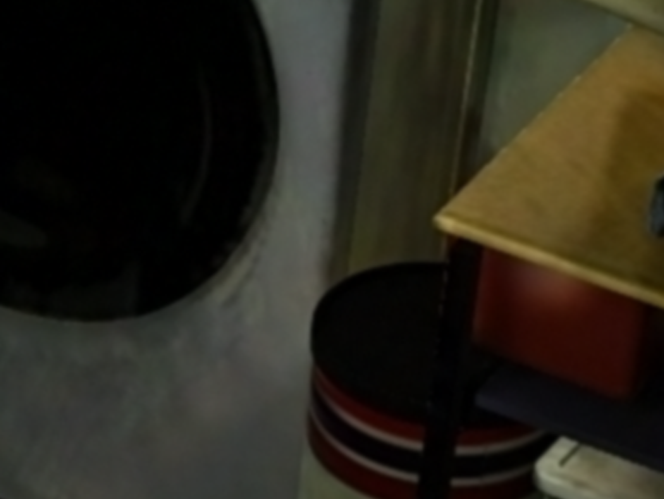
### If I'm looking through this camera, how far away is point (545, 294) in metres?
Around 3.59 meters.

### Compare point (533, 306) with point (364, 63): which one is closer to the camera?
Point (533, 306).

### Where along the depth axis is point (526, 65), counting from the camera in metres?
Around 4.23 meters.

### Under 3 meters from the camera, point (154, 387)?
No.

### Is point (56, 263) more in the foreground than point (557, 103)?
No.

